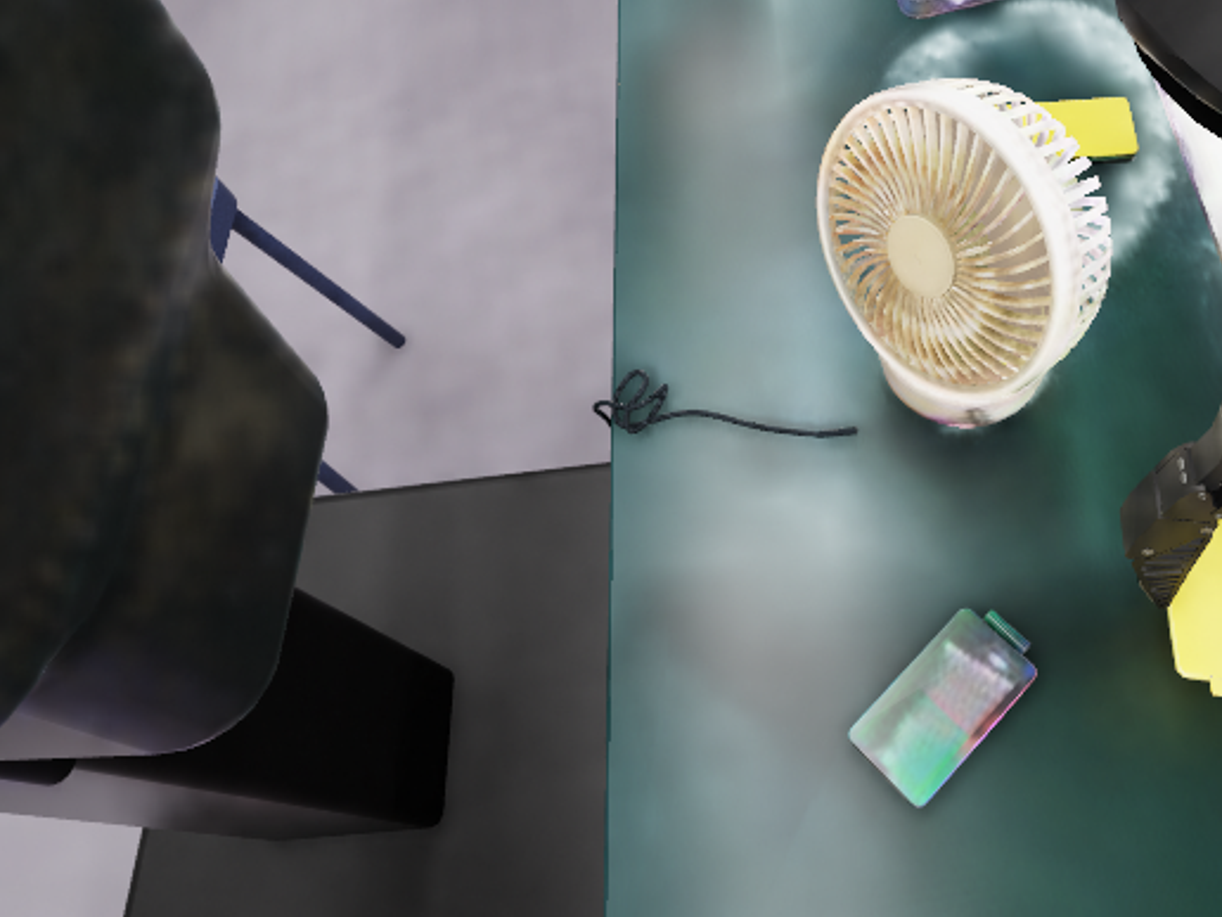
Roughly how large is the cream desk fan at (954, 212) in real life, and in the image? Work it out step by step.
Actual span ≈ 13.8 cm
Edge pixels: (884, 90), (1046, 372)
Span in the image = √((1046 - 884)² + (372 - 90)²) = 325 px
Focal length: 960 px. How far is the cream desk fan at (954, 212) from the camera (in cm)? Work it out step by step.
Depth = focal length × actual span / span in the image = 960 × 13.8 / 325 = 40.8 cm
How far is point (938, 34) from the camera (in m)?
0.733
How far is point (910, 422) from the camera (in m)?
0.581
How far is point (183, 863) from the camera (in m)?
0.930
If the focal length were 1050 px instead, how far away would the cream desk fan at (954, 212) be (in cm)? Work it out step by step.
Depth = focal length × actual span / span in the image = 1050 × 13.8 / 325 = 44.6 cm
